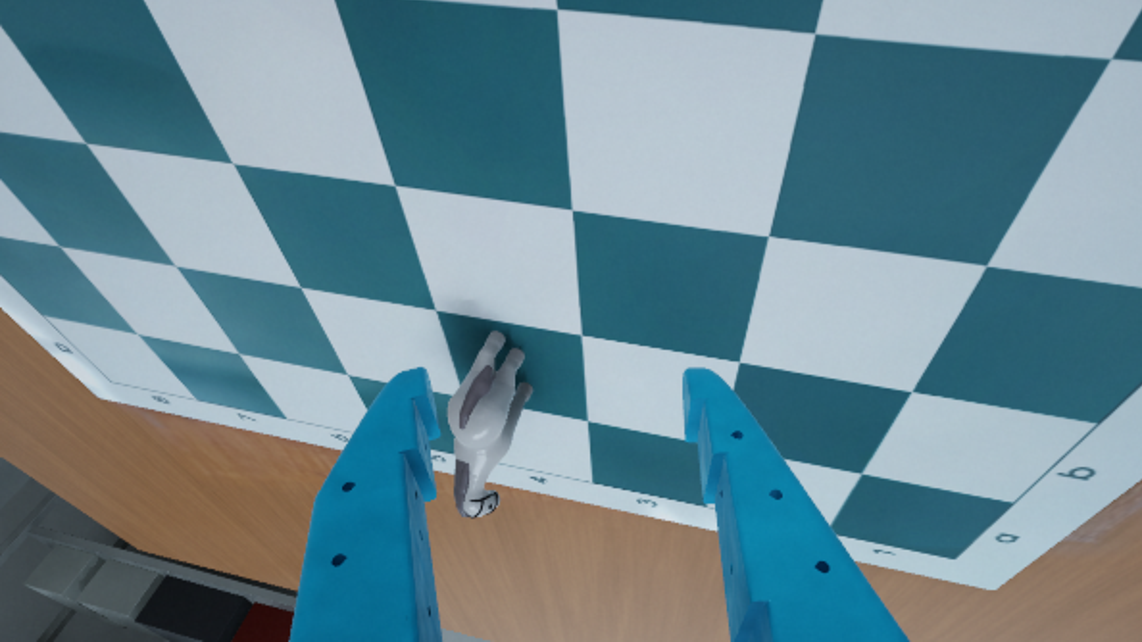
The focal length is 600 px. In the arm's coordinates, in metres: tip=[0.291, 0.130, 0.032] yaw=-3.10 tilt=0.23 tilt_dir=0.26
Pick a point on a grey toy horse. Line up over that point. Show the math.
Grey toy horse: at (485, 408)
Going straight down, the gripper lands at: (663, 135)
Gap right in the picture ≈ -0.051 m
Gap up in the picture ≈ -0.093 m
Picture right, in the arm's axes = (cos(yaw), sin(yaw)) = (cos(-3.10), sin(-3.10)) = (-0.999, -0.042)
Picture up, in the arm's axes = (-sin(yaw), cos(yaw)) = (0.042, -0.999)
Move = gap right × picture right + gap up × picture up = -0.051 × (-0.999, -0.042) + (-0.093) × (0.042, -0.999) = (0.047, 0.095) m
New position = tip + move = (0.291, 0.130) + (0.047, 0.095) = (0.338, 0.225) m
Distance to move = √(0.047² + 0.095²) = 0.106 m
Lined up to begin with (within 0.02 m)? 0.106 ≥ 0.02, so no
